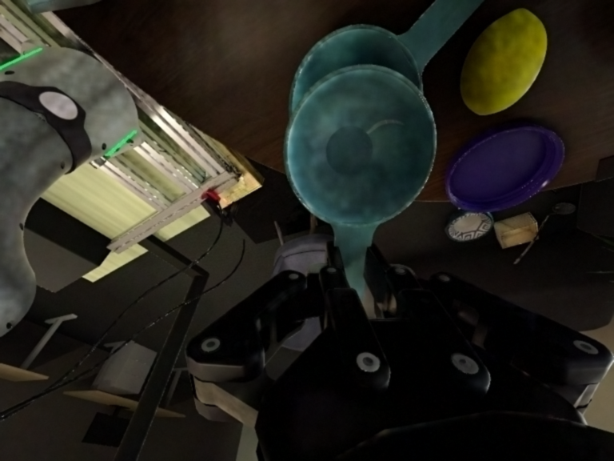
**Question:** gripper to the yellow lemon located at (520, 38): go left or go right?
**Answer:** right

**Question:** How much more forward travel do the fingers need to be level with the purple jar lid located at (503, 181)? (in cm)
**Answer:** about 11.1 cm

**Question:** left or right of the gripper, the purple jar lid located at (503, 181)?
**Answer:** right

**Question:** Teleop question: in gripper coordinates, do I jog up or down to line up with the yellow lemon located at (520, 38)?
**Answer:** up

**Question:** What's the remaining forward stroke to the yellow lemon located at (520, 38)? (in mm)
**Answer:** about 31 mm

